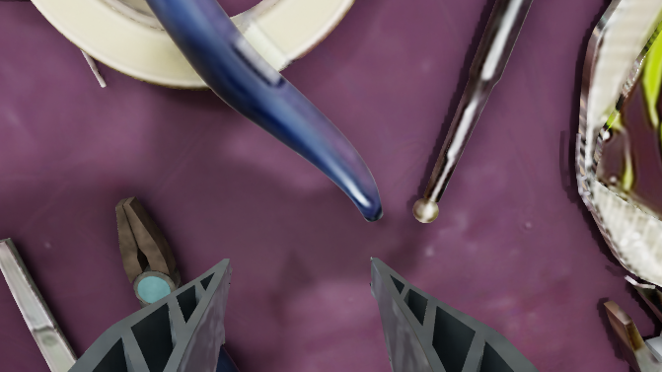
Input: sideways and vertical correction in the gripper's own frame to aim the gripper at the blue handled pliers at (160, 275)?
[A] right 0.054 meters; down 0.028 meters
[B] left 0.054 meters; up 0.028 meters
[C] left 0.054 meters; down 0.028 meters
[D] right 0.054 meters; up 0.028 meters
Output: [C] left 0.054 meters; down 0.028 meters
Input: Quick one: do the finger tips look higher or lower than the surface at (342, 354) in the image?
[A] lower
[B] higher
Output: [B] higher
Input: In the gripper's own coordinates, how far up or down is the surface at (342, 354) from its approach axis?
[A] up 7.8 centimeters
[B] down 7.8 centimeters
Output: [B] down 7.8 centimeters
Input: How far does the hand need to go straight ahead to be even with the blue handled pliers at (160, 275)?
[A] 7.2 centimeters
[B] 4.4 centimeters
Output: [B] 4.4 centimeters
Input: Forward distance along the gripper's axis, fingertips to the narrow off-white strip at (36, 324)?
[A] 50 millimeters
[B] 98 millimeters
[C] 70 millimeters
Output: [A] 50 millimeters
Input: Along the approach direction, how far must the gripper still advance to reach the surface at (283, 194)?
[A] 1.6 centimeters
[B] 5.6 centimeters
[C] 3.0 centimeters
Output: [B] 5.6 centimeters
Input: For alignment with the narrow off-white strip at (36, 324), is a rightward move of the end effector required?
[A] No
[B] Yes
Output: [A] No
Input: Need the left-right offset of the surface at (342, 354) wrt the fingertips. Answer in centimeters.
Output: right 2.0 centimeters
